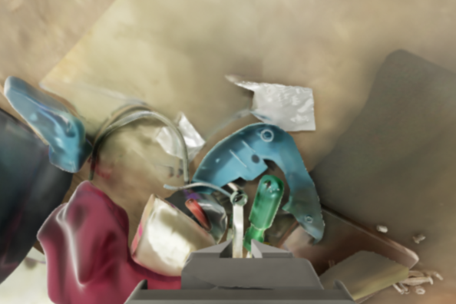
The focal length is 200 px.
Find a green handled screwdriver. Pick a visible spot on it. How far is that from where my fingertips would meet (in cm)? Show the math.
Where the fingertips would meet: at (242, 246), depth ≈ 18.8 cm
Green handled screwdriver: at (259, 219), depth ≈ 21.3 cm
Forward = object depth - fingertip depth = 21.3 - 18.8 = 2.5 cm
Right of the fingertips ≈ 1.8 cm
Down from the fingertips ≈ -1.6 cm
Straight-line distance = √(forward² + right² + down²) = √(2.5² + 1.8² + (-1.6)²) = 3.5 cm
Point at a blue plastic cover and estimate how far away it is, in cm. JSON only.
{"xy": [268, 143], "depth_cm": 20.3}
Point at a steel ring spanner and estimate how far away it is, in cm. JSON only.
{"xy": [237, 223], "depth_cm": 22.4}
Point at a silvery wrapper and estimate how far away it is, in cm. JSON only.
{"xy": [280, 111], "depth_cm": 18.3}
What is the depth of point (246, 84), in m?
0.180
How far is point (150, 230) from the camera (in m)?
0.175
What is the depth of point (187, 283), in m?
0.103
